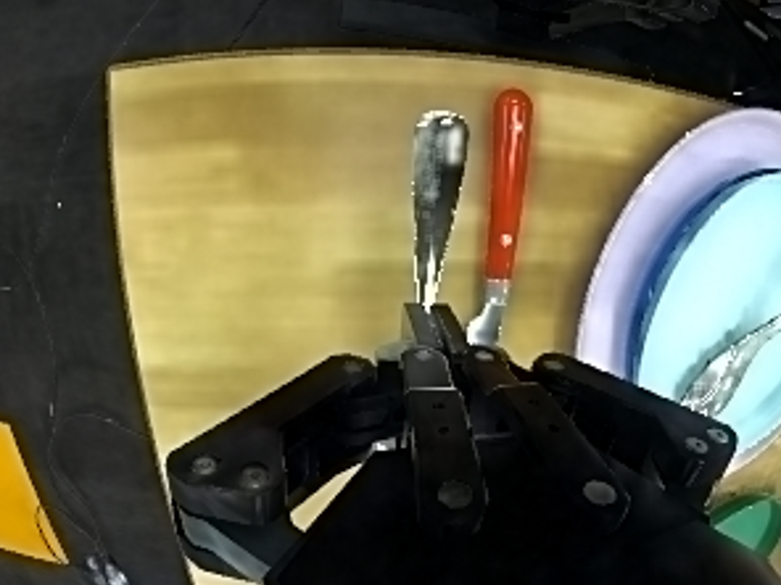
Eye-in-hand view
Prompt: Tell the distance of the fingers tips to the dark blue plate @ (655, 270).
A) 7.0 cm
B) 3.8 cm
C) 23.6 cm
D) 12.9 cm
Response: D

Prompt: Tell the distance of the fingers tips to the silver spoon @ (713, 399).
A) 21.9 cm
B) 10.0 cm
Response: A

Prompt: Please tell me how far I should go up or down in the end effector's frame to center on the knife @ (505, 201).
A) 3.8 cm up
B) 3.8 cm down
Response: A

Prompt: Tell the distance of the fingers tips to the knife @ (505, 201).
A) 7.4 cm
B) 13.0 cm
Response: A

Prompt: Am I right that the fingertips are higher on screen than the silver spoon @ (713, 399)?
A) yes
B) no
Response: A

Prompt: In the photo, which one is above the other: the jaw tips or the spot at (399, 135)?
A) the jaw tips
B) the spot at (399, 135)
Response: B

